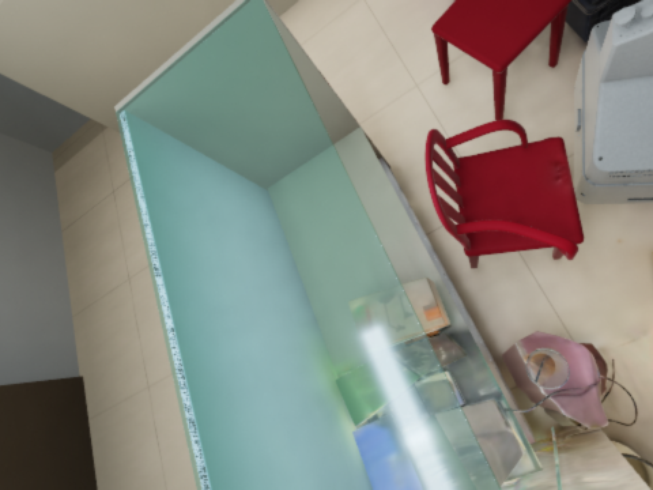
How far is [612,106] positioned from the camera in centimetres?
95.6

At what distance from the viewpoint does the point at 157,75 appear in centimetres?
91.2

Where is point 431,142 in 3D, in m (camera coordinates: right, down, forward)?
(0.283, -0.270, 0.966)

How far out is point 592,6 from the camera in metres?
1.27

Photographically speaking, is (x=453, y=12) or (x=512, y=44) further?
(x=453, y=12)

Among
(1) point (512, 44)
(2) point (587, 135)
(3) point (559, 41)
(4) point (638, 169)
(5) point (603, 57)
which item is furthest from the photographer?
(3) point (559, 41)

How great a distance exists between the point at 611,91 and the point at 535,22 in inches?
16.43

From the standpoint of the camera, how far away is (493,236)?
1126mm

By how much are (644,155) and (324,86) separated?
35.74 inches

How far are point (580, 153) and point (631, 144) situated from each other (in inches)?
8.53

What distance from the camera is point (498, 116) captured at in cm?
147.6

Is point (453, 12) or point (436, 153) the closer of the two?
point (436, 153)

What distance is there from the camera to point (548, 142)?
3.633 ft

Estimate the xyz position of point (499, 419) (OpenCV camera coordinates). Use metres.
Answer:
(0.452, 0.450, 0.937)

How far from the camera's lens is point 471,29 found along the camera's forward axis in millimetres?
1291

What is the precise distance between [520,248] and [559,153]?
312mm

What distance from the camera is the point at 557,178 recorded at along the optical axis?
107.8 cm

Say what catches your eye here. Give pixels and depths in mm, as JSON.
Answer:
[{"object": "red stool", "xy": [514, 22], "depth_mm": 1225}, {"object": "red seat", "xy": [508, 178], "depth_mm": 1140}]
